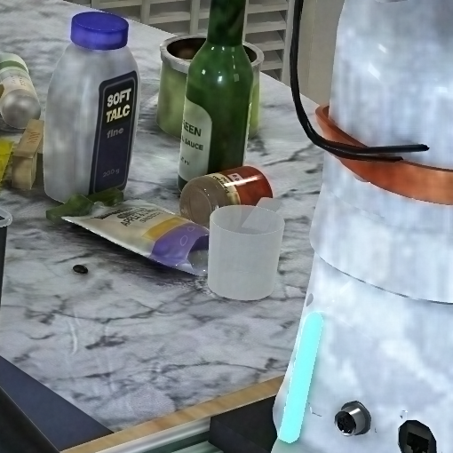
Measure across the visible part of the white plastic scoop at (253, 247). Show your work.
Physical size ≈ 4.8 cm
Edge pixels: (208, 246), (280, 249)
Apparent size = √((280 − 208)² + (249 − 246)²) = 72 px
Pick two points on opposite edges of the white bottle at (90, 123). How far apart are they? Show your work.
Physical size ≈ 7.0 cm
Edge pixels: (44, 120), (136, 127)
Apparent size = √((136 − 44)² + (127 − 120)²) = 92 px
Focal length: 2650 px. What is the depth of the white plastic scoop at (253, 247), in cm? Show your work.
Distance from the camera = focal length × physical size / apparent size = 2650 × 4.8 / 72 = 176.7 cm
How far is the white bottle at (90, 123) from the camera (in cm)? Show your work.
Distance from the camera = focal length × physical size / apparent size = 2650 × 7.0 / 92 = 201.6 cm
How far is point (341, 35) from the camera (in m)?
1.31
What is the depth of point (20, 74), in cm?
205.6
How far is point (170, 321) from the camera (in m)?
1.74
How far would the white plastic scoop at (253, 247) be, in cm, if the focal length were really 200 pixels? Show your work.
Distance from the camera = focal length × physical size / apparent size = 200 × 4.8 / 72 = 13.3 cm
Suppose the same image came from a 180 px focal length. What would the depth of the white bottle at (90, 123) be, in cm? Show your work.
Distance from the camera = focal length × physical size / apparent size = 180 × 7.0 / 92 = 13.7 cm
